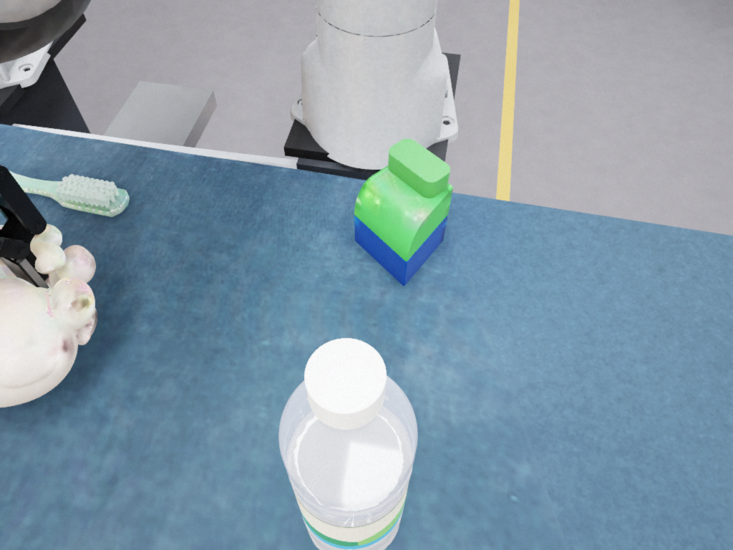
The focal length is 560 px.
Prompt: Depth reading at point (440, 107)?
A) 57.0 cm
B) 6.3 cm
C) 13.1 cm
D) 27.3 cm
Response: A

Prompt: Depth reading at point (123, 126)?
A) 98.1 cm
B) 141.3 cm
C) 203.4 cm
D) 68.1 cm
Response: D

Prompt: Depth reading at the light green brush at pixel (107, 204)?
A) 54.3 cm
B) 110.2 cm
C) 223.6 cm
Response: A

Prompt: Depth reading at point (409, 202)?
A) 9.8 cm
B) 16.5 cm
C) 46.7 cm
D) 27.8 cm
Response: C

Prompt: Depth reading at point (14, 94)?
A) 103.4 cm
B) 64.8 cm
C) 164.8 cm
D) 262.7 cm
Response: B

